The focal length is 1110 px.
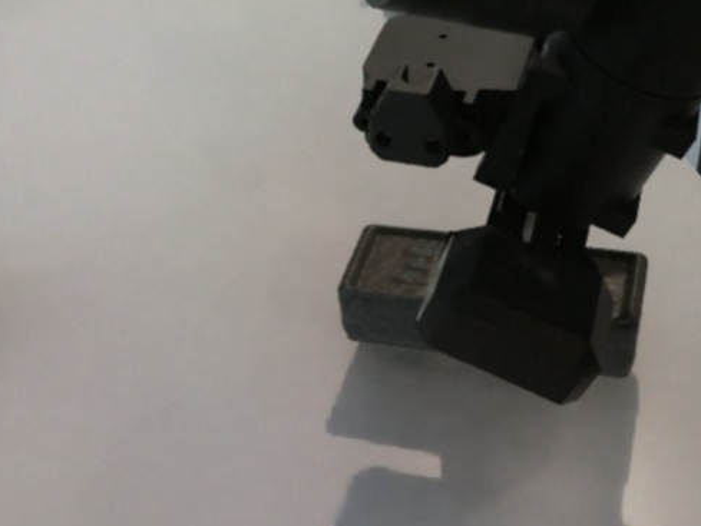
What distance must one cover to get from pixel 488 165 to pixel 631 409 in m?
0.145

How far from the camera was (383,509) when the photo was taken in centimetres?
45.2

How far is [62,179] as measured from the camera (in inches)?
25.57

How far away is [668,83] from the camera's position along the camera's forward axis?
1.197ft

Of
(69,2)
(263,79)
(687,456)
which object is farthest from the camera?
(69,2)

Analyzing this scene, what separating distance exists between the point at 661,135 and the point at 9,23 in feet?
1.865

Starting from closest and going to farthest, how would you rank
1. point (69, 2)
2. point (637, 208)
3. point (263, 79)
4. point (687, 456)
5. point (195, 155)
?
1. point (637, 208)
2. point (687, 456)
3. point (195, 155)
4. point (263, 79)
5. point (69, 2)

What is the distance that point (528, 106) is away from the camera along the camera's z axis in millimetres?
388

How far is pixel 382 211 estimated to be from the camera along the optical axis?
1.980 feet

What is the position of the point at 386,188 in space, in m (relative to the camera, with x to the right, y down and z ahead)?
(0.020, -0.041, 0.619)

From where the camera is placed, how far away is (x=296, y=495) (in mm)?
460

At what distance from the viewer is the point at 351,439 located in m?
0.481

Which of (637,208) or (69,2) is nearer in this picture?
(637,208)

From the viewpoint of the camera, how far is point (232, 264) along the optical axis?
0.578 m

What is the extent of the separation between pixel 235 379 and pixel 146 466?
0.201 ft

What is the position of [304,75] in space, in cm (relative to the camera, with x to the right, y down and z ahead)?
(-3.0, -12.1, 71.9)

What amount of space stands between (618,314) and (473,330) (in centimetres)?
11.0

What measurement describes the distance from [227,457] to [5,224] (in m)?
0.226

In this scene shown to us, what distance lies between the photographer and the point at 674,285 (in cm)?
54.1

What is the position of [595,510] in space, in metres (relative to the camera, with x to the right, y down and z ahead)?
(0.097, 0.099, 0.444)

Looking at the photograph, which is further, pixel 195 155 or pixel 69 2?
pixel 69 2

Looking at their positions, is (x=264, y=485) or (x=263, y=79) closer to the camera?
(x=264, y=485)

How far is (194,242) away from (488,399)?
0.190m
